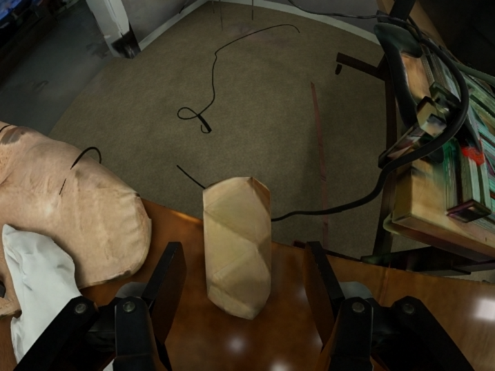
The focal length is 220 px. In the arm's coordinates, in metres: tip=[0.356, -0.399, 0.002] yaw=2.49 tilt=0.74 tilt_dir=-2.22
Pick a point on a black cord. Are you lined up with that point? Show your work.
Black cord: at (439, 52)
Spot straight below the gripper: (244, 254)
Gap right in the picture ≈ 0.187 m
Gap up in the picture ≈ 0.159 m
Picture right, in the arm's axes = (cos(yaw), sin(yaw)) = (cos(2.49), sin(2.49)) = (-0.795, 0.606)
Picture up, in the arm's axes = (-sin(yaw), cos(yaw)) = (-0.606, -0.795)
Move = gap right × picture right + gap up × picture up = 0.187 × (-0.795, 0.606) + 0.159 × (-0.606, -0.795) = (-0.245, -0.013) m
Target = tip + move = (0.356, -0.399) + (-0.245, -0.013) = (0.111, -0.412) m
Length of the move = √((-0.245)² + (-0.013)²) = 0.245 m
Lined up (within 0.02 m)? 0.245 ≥ 0.02, so no
